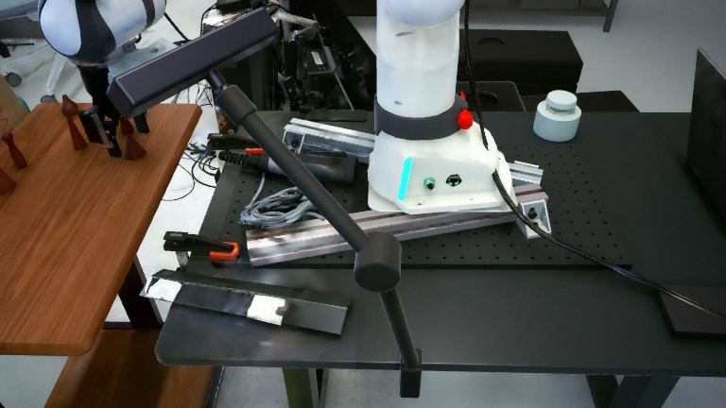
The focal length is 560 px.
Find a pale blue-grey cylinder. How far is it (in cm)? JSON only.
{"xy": [565, 116], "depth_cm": 103.5}
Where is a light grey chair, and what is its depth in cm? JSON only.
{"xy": [60, 61], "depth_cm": 262.7}
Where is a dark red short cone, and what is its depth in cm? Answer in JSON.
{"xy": [136, 151], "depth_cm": 100.7}
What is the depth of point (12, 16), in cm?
236.4
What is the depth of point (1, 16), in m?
2.339
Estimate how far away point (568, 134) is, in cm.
105.0
